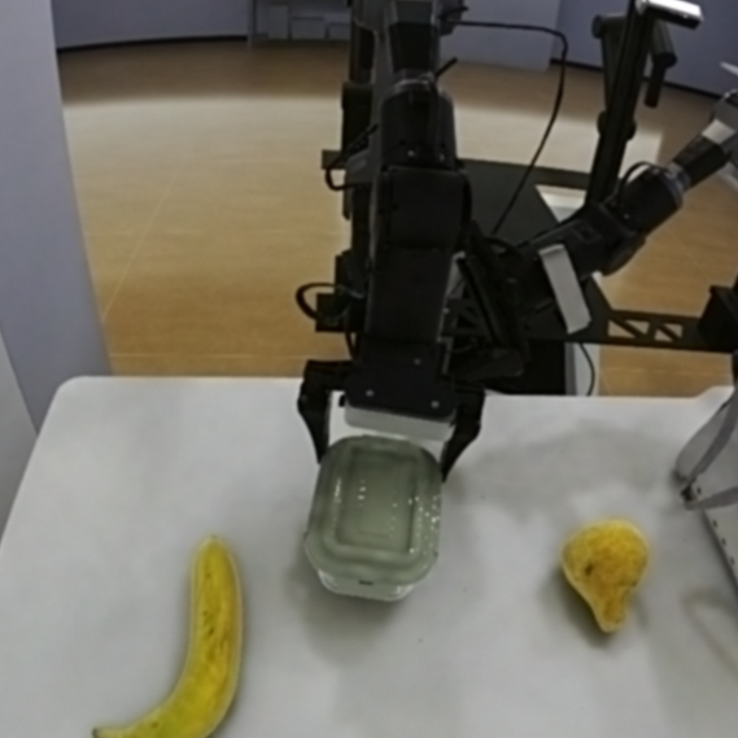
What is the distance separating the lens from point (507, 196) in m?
1.335

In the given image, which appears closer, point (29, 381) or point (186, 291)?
point (29, 381)

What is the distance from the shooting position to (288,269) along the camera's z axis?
234.1 cm

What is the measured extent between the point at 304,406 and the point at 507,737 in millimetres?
298

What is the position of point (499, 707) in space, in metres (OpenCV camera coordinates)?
(0.100, 0.251, 0.422)

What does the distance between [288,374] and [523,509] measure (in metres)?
1.362

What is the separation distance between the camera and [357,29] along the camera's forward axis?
4.268ft

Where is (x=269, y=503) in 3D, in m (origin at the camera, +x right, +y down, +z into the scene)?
(-0.090, 0.121, 0.558)

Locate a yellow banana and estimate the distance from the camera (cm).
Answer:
(213, 698), 38.2 cm

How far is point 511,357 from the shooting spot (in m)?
0.575

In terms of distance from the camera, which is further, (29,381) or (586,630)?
(29,381)

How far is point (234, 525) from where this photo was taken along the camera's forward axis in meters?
0.536

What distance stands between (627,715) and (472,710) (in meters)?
0.126

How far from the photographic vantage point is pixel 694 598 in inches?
19.77

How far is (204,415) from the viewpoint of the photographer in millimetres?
640

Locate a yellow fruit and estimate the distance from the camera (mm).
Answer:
[601,567], 463 mm

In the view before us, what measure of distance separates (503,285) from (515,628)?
298 millimetres

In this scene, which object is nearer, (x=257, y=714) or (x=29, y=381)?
(x=257, y=714)

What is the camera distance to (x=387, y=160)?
42.5cm
